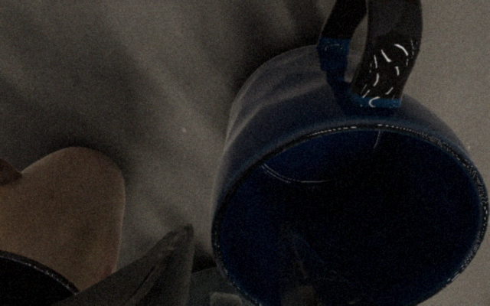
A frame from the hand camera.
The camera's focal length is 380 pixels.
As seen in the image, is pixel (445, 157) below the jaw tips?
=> No.
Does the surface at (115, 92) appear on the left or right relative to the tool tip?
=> My answer: left.
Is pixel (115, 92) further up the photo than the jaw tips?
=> Yes.
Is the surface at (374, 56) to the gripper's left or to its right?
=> My answer: right.
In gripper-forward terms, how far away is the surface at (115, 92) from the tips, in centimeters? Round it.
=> Something like 8 cm.
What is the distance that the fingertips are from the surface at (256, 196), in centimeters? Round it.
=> Looks like 5 cm.
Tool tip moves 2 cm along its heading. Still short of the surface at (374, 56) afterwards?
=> No
